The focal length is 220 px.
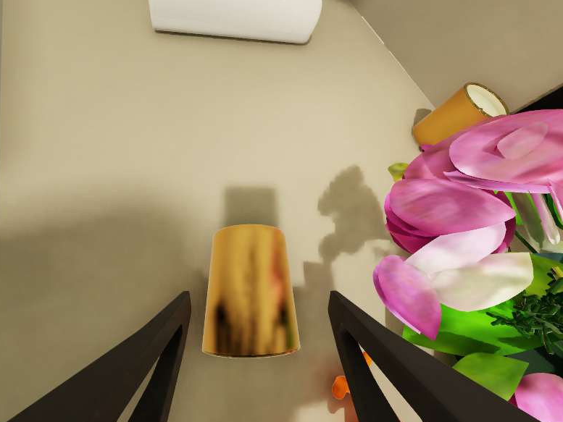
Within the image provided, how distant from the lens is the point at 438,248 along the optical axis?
0.332 feet

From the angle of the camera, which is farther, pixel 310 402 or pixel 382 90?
pixel 382 90

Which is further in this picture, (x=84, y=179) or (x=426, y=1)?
(x=426, y=1)

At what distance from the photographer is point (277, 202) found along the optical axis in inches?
7.43

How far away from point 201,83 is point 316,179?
151 millimetres

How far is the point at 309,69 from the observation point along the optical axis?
271mm

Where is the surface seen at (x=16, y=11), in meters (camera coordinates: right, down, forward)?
(-0.249, -0.187, 0.152)

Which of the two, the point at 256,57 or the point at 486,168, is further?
the point at 256,57

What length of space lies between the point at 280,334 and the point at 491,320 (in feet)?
0.392

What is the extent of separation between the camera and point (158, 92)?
7.10 inches

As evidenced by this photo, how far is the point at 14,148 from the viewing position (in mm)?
123

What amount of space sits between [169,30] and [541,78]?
38.6 centimetres

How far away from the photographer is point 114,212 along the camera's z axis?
5.38 inches

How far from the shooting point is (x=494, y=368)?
131 millimetres

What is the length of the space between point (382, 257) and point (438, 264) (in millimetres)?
108

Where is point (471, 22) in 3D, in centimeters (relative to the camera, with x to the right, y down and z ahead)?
(21.5, -22.4, 27.7)

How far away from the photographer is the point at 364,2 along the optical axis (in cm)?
36.2
